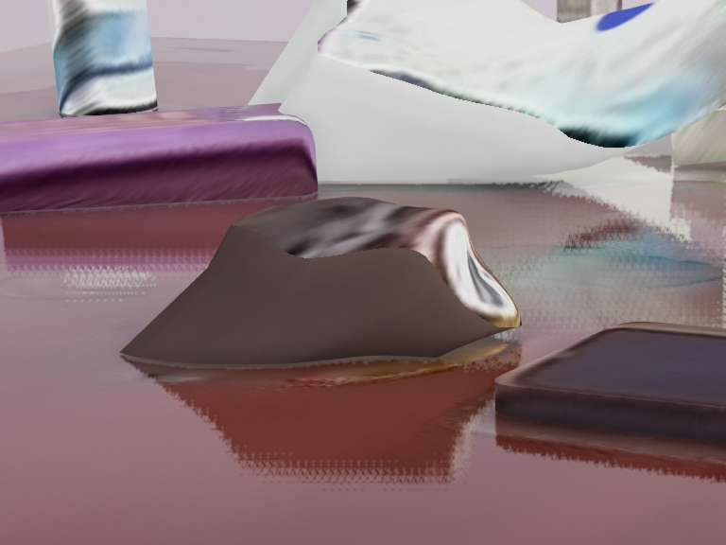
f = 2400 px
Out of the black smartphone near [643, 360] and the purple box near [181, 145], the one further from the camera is the purple box.
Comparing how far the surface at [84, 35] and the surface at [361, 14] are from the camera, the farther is the surface at [84, 35].
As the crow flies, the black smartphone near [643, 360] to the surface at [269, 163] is 297 millimeters.
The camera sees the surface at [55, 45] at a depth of 1088 millimeters.
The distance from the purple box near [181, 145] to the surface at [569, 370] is 306 millimeters.
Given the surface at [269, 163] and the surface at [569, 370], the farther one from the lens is the surface at [269, 163].
